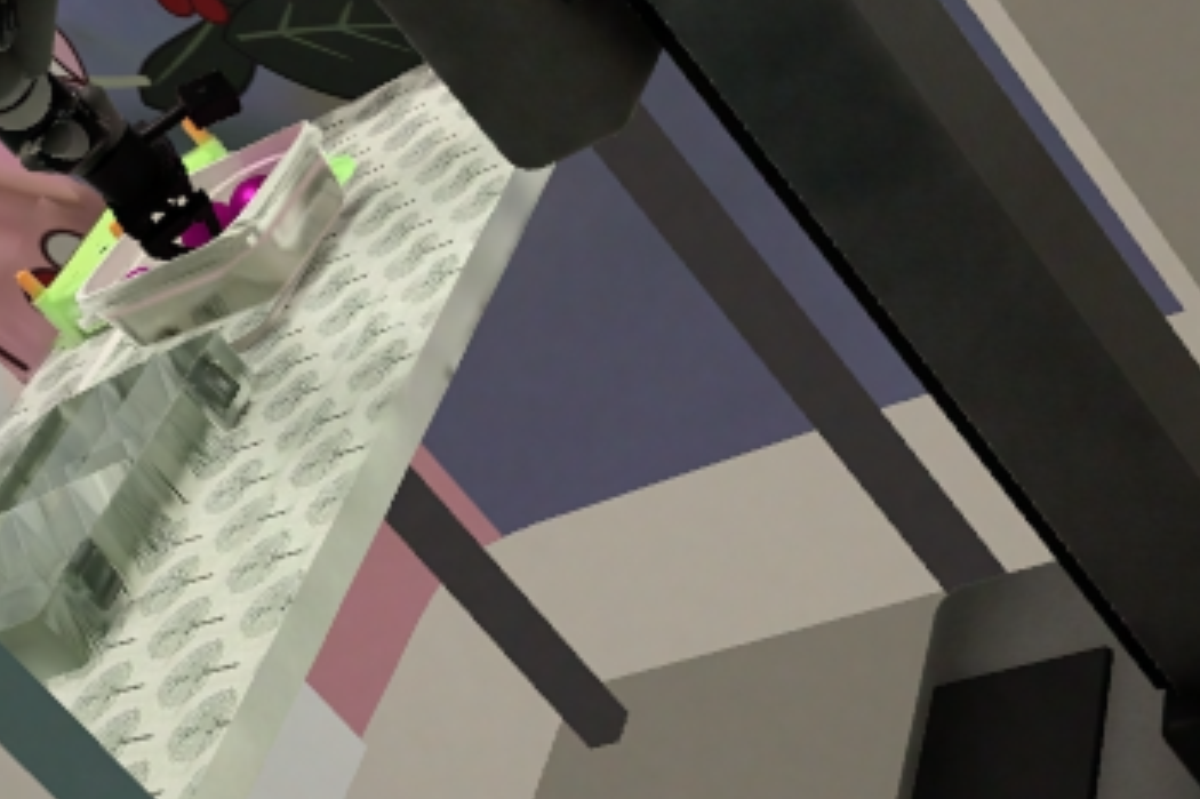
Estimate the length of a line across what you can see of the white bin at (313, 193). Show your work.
Physical span: about 23.8 cm
Opposite edges: (79, 307), (341, 185)
Span in the image = sqrt((341 - 79)^2 + (307 - 185)^2) = 289 px
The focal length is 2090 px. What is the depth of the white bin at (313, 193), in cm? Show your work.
Depth = focal length * physical span / span in the image = 2090 * 23.8 / 289 = 172.1 cm
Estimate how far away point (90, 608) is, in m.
1.326
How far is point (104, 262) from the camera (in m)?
1.760
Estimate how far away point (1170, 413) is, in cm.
124.2
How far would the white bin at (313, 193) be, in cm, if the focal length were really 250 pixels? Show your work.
Depth = focal length * physical span / span in the image = 250 * 23.8 / 289 = 20.6 cm
